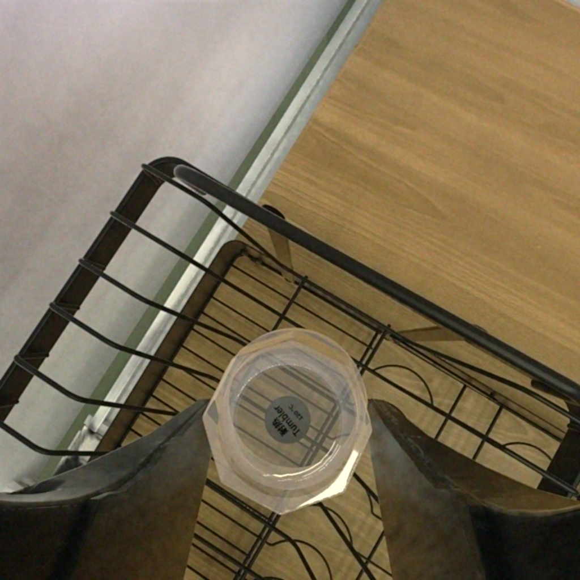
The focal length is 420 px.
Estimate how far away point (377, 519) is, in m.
0.389
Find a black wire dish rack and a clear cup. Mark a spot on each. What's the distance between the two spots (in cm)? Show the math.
Black wire dish rack: at (568, 477), depth: about 15.4 cm
Clear cup: at (301, 385), depth: about 12.7 cm
Offset across the image: about 10.6 cm
Depth offset = 15.4 - 12.7 = 2.7 cm
Distance = sqrt(offset across the image^2 + depth offset^2) = sqrt(10.6^2 + 2.7^2) = 10.9 cm
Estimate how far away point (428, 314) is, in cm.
13.7
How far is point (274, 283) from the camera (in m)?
0.418
